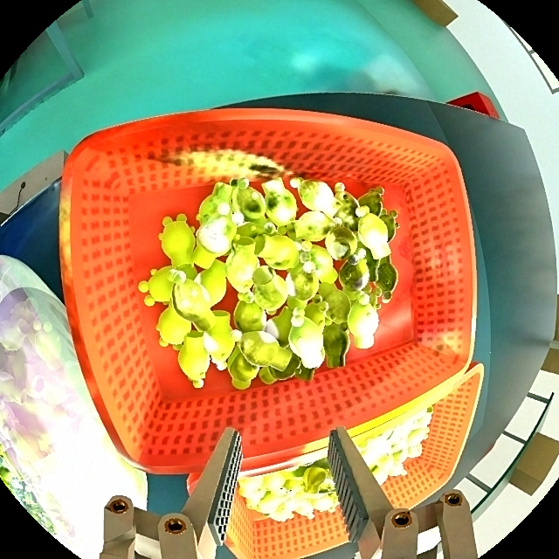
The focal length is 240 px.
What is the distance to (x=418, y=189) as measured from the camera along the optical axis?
10.10 inches

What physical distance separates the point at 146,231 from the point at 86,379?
152 mm

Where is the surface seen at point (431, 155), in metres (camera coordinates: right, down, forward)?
(0.175, -0.142, 0.206)

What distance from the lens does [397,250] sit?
0.284 metres

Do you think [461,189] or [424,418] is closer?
[461,189]

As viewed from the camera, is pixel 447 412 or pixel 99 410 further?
pixel 447 412

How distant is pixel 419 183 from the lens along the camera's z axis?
0.253 m

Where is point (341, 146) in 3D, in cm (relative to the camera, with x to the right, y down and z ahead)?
(5.7, -12.4, 19.1)

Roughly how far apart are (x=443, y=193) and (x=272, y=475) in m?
0.416

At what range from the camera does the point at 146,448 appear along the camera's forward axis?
0.148 meters

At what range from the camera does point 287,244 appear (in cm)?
20.8

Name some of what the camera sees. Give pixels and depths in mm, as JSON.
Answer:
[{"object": "green toy frog", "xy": [303, 329], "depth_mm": 198}]

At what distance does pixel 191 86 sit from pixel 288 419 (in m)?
1.386

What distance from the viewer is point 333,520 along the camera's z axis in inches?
9.44

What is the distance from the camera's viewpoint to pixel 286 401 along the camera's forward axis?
0.219 meters

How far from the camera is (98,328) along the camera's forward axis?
0.459 feet

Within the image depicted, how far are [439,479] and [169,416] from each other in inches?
19.00

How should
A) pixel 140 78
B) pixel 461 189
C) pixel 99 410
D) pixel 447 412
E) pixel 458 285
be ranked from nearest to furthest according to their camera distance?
pixel 99 410 < pixel 461 189 < pixel 458 285 < pixel 447 412 < pixel 140 78
